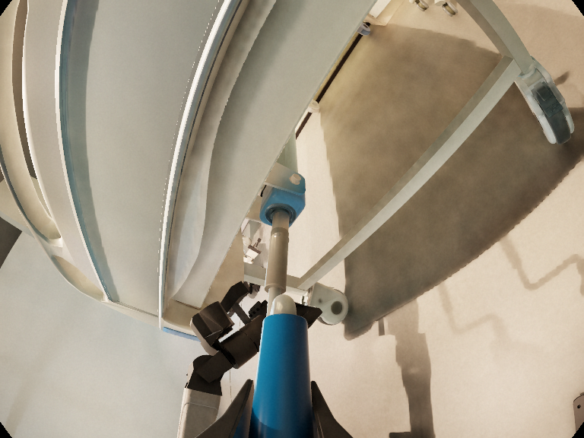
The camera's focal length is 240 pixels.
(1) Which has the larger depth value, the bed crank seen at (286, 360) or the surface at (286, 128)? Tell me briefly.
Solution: It would be the surface at (286, 128).
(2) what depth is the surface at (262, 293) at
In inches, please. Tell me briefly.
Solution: Close to 63.1 inches.
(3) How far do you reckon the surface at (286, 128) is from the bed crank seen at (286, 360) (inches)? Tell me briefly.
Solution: Straight line: 7.3 inches.
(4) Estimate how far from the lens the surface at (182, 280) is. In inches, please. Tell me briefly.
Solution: The surface at (182, 280) sits about 14.0 inches away.
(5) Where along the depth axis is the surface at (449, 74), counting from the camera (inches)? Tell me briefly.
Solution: 23.4 inches from the camera.
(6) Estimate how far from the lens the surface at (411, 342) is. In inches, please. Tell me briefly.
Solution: Depth: 18.8 inches.
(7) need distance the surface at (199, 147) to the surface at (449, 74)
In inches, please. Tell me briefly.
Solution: The distance is about 33.0 inches.
